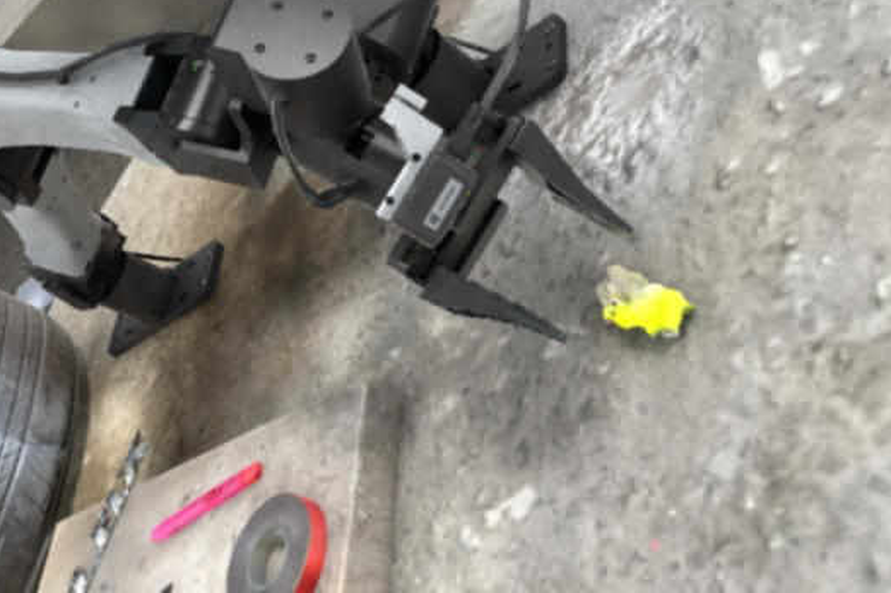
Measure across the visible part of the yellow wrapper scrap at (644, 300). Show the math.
Real size ≈ 2.6 cm
Opposite edges: (633, 326), (652, 284)
Apparent size = √((652 - 633)² + (326 - 284)²) = 46 px
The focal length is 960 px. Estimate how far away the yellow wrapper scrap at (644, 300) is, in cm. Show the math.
Depth = focal length × real size / apparent size = 960 × 2.6 / 46 = 54.3 cm
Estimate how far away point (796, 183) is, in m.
0.530
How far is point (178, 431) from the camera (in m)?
0.904
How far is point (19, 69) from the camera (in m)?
0.604
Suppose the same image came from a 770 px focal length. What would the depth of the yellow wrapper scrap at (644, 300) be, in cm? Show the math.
Depth = focal length × real size / apparent size = 770 × 2.6 / 46 = 43.5 cm
